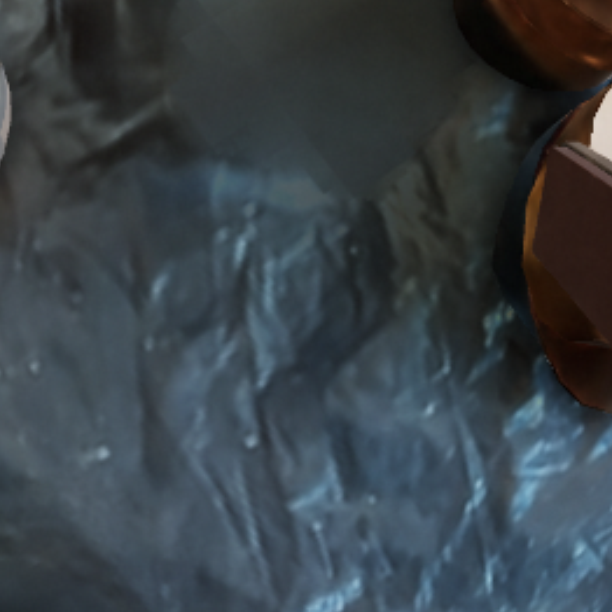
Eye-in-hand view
> Tell me the distance from the camera to the large wooden disc at <594, 365>.
A: 14.3 cm B: 6.8 cm
A
> Which has the lower depth value, point <508, 255> or point <587, 276>?
A: point <587, 276> B: point <508, 255>
A
> When you look at this photo, can you tell me which of the two, point <515, 237> or point <552, 260>, is positioned farther away from the camera that took it?
A: point <515, 237> B: point <552, 260>
A
> Next, the distance between point <592, 108> and the large wooden disc at <594, 365>.
A: 3.1 cm B: 2.2 cm C: 6.2 cm D: 4.4 cm
C
> Guess how far point <592, 108> is from the lens.
A: 13.4 cm B: 6.4 cm
A
